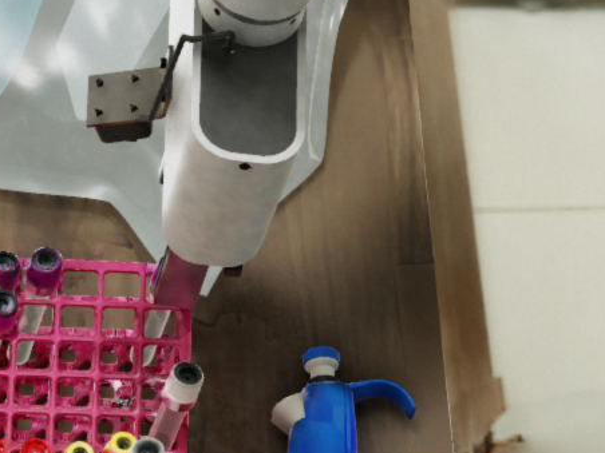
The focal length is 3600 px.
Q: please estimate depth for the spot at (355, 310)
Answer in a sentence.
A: The spot at (355, 310) sits about 180cm away.
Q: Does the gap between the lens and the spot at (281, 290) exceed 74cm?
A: Yes
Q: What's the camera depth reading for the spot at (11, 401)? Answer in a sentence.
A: It's 168cm away.
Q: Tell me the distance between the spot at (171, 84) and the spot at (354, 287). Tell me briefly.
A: approx 26cm
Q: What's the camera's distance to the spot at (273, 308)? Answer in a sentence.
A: It's roughly 180cm from the lens.
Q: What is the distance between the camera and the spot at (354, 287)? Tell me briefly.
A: 181cm.
